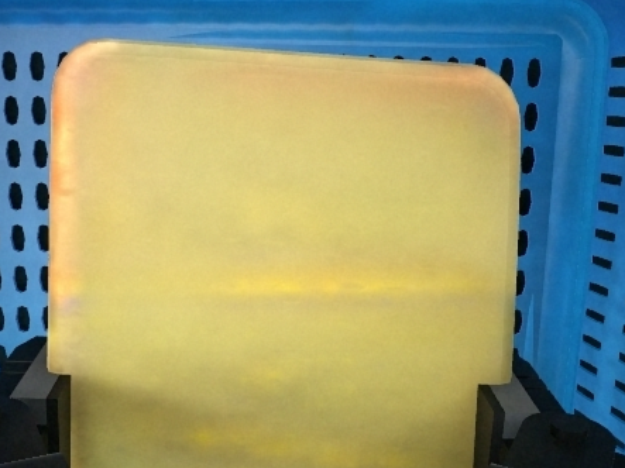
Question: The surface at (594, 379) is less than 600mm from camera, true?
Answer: Yep.

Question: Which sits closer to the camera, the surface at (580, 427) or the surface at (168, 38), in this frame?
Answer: The surface at (580, 427).

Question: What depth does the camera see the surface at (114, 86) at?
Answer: 120mm.

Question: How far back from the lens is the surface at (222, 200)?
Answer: 123mm.

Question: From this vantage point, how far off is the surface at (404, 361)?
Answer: 127mm.

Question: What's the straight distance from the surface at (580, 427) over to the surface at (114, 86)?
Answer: 78mm.

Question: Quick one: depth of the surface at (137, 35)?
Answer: 229mm.

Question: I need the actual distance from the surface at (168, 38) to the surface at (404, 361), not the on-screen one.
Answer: 135mm.

